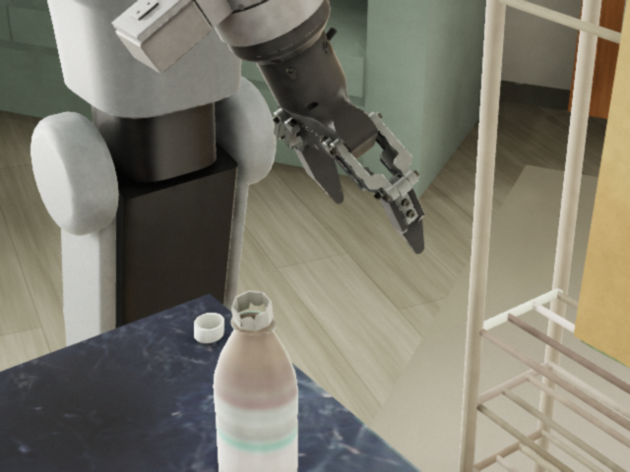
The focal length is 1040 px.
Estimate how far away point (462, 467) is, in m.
1.718
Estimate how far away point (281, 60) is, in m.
0.653
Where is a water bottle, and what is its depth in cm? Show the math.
Pixel: (240, 382)
Edge pixels: (213, 381), (297, 381)
Apparent size = 297 - 213 = 84 px
Actual size: about 6.4 cm
Depth = focal length * actual size / apparent size = 1040 * 6.4 / 84 = 79.2 cm
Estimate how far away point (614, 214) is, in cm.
124.3
